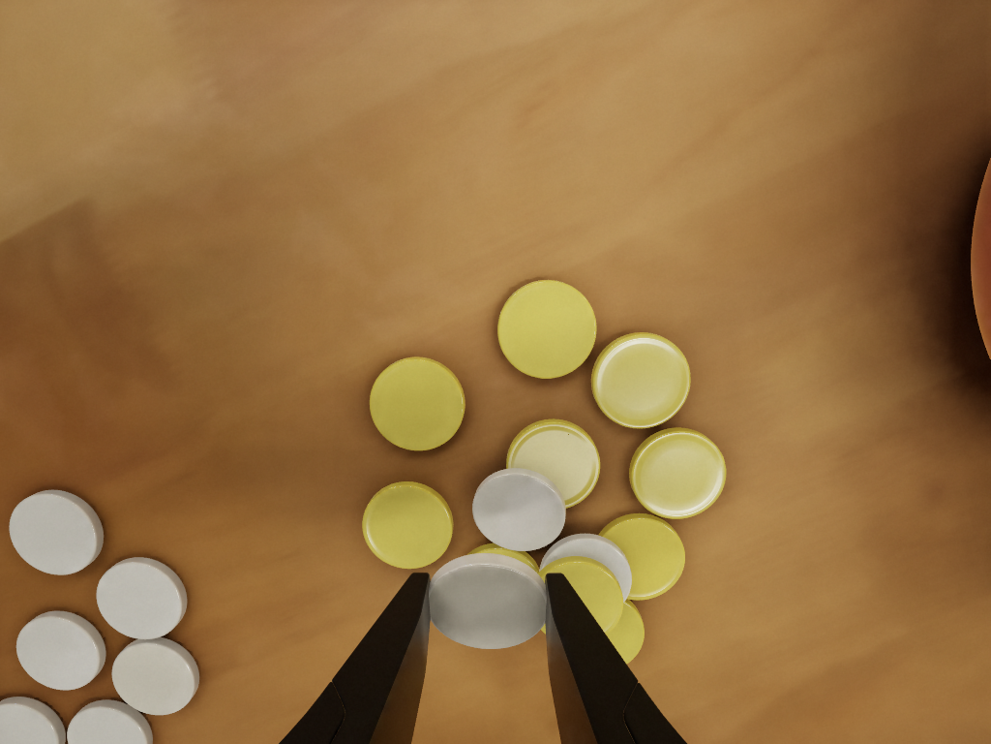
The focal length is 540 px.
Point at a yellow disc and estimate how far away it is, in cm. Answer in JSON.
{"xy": [684, 460], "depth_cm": 16.3}
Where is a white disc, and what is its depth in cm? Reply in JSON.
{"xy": [487, 583], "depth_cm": 12.2}
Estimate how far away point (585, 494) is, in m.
0.17
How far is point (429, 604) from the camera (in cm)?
12.5
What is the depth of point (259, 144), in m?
0.15
